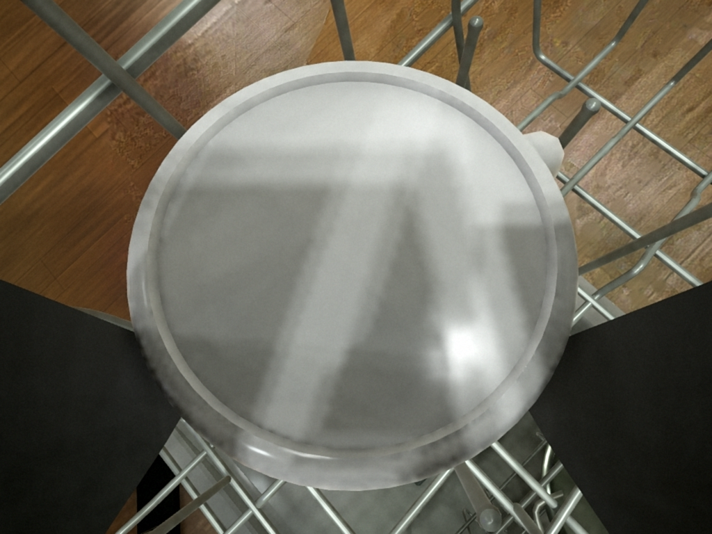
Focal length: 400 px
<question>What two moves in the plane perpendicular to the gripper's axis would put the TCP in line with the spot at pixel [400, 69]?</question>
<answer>9 mm right; 61 mm up.</answer>
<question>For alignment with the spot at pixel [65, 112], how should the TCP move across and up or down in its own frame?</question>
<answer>57 mm left; 53 mm up.</answer>
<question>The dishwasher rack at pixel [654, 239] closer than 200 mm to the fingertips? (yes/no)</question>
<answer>Yes.</answer>
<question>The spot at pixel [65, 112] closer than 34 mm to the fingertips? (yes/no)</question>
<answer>No.</answer>
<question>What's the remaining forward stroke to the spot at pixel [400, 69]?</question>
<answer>Roughly 13 mm.</answer>
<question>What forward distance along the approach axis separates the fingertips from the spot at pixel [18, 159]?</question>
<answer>Roughly 5 mm.</answer>
